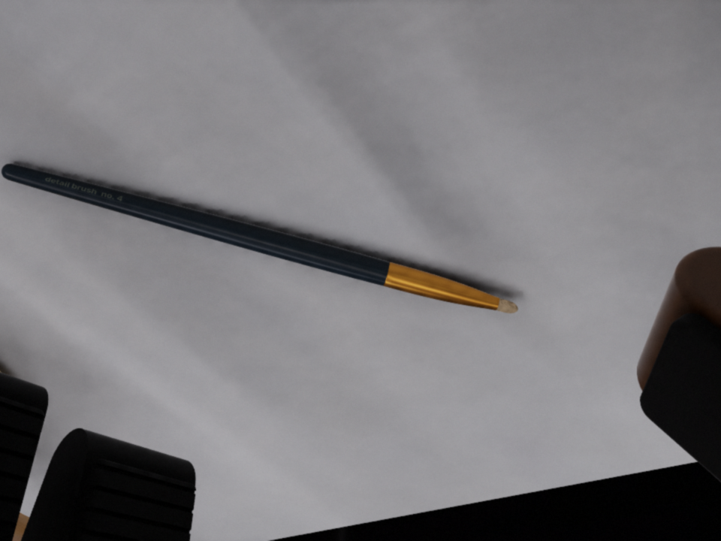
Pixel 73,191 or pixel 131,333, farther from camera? pixel 131,333
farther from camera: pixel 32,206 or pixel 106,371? pixel 106,371
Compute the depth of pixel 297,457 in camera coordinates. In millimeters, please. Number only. 301
